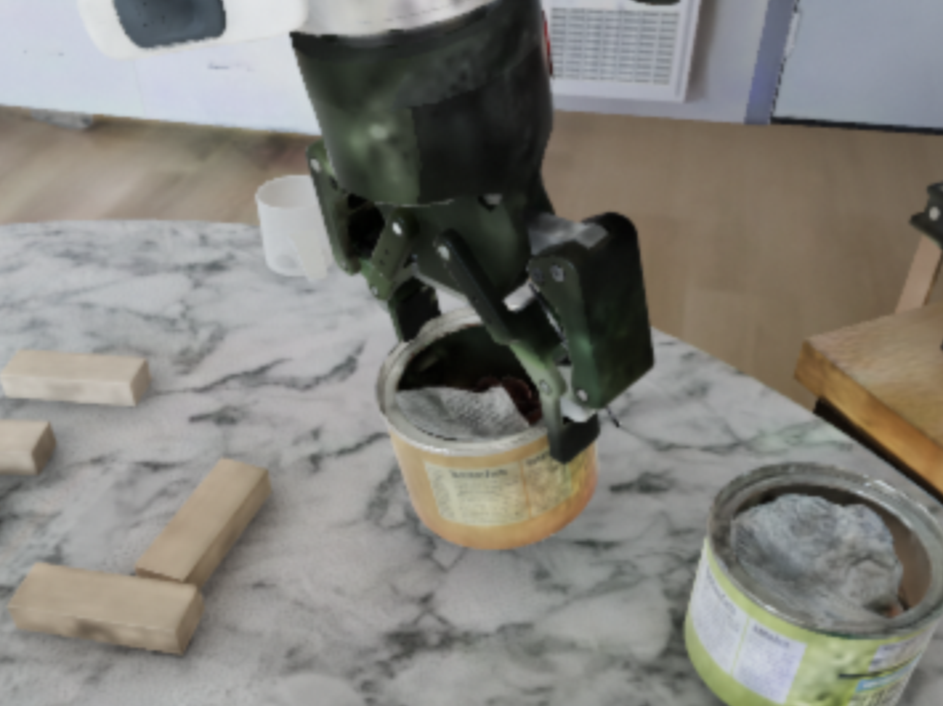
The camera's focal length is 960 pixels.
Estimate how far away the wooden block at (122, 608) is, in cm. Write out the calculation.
Actual size: about 7.7 cm
Edges: (16, 592), (198, 621)
Apparent size = sqrt((198 - 16)^2 + (621 - 592)^2) = 184 px
Distance from the camera = focal length * actual size / apparent size = 960 * 7.7 / 184 = 40.2 cm
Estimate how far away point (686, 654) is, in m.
0.386
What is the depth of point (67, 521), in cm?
45.3
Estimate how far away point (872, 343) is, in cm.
58.8
